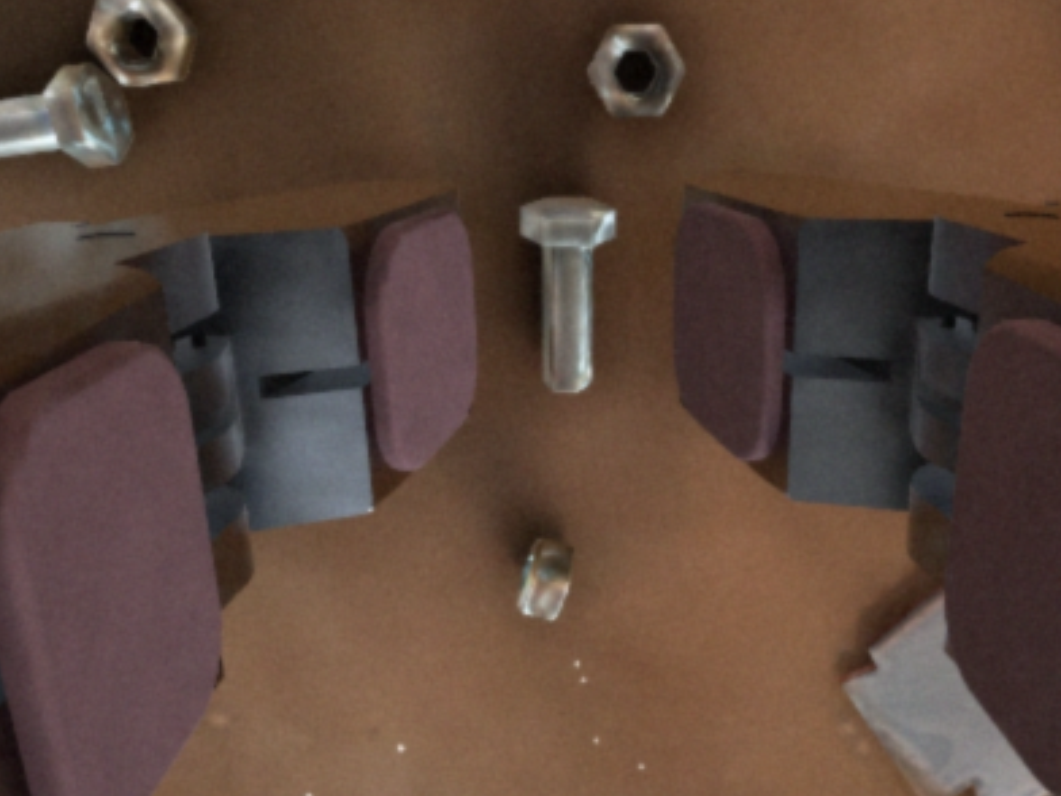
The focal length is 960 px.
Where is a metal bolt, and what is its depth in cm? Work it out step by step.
Pixel: (561, 245)
Opposite edges: (567, 197), (567, 391)
Size in the image = 391 - 197 = 194 px
True size ≈ 3.2 cm
Depth = focal length * true size / size in the image = 960 * 3.2 / 194 = 15.8 cm
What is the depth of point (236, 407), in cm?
10.0
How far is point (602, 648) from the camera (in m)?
0.184
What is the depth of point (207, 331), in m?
0.100
